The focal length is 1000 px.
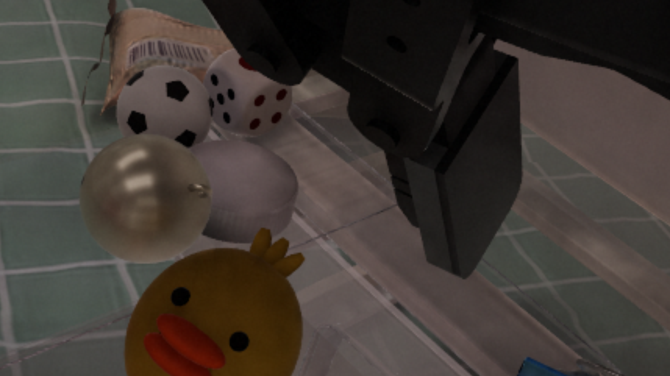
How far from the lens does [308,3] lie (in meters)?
0.132

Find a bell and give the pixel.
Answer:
[164, 197]

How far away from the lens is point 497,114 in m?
0.147

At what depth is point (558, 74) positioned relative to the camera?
194 mm

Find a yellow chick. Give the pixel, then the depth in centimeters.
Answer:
(242, 356), 17.4 centimeters

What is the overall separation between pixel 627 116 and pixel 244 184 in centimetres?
9.6

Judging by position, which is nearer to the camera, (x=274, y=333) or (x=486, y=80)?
(x=486, y=80)

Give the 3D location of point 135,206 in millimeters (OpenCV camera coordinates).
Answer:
(-42, 4, 208)

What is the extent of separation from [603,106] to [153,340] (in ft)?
0.307

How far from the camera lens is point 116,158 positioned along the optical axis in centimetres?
21.2

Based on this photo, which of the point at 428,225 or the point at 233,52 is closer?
the point at 428,225

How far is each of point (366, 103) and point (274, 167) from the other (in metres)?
0.121

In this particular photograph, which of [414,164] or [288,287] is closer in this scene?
[414,164]

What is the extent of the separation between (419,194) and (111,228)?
88 mm

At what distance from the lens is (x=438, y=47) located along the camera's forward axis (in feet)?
0.327

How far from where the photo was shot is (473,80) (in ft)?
0.449

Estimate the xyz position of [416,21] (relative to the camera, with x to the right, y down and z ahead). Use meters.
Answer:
(0.008, -0.016, 0.098)

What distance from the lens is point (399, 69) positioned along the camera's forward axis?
108 millimetres

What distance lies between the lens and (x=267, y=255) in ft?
0.612
